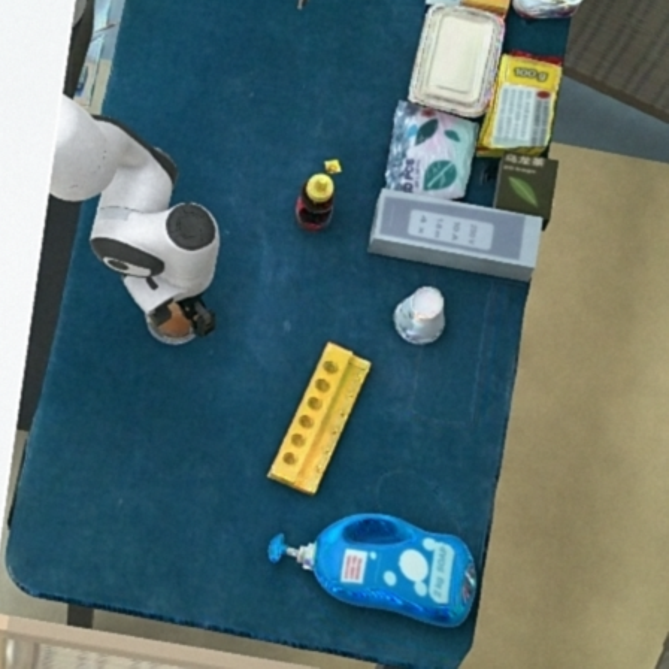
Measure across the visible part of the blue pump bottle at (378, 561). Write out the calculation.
Actual span ~ 30.3 cm
Opposite edges: (274, 536), (476, 585)
Span in the image = sqrt((476 - 274)**2 + (585 - 536)**2) = 208 px
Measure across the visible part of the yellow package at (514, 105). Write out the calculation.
Actual span ~ 10.0 cm
Opposite edges: (490, 101), (553, 113)
Span in the image = sqrt((553 - 490)**2 + (113 - 101)**2) = 64 px
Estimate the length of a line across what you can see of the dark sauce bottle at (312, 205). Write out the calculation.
Actual span ~ 5.6 cm
Opposite edges: (297, 201), (332, 210)
Span in the image = sqrt((332 - 297)**2 + (210 - 201)**2) = 36 px
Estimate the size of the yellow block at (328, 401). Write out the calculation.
Actual span ~ 22.8 cm
Opposite edges: (290, 486), (350, 352)
Span in the image = sqrt((350 - 290)**2 + (486 - 352)**2) = 147 px
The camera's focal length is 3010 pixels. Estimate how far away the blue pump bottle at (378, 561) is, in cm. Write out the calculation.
Depth = focal length * actual span / span in the image = 3010 * 30.3 / 208 = 438.5 cm
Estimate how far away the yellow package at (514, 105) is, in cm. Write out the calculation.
Depth = focal length * actual span / span in the image = 3010 * 10.0 / 64 = 470.3 cm
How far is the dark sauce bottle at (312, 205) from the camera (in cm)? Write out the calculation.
Depth = focal length * actual span / span in the image = 3010 * 5.6 / 36 = 468.2 cm
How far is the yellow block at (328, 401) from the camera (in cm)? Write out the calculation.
Depth = focal length * actual span / span in the image = 3010 * 22.8 / 147 = 466.9 cm
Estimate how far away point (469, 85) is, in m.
4.650
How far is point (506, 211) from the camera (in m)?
4.578
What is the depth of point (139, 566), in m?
4.434
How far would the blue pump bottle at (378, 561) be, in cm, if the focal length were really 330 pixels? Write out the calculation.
Depth = focal length * actual span / span in the image = 330 * 30.3 / 208 = 48.1 cm
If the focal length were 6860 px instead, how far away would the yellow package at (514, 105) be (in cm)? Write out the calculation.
Depth = focal length * actual span / span in the image = 6860 * 10.0 / 64 = 1071.9 cm
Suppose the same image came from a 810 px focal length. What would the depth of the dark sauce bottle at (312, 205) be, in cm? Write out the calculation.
Depth = focal length * actual span / span in the image = 810 * 5.6 / 36 = 126.0 cm
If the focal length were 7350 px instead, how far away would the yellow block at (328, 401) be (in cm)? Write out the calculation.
Depth = focal length * actual span / span in the image = 7350 * 22.8 / 147 = 1140.0 cm
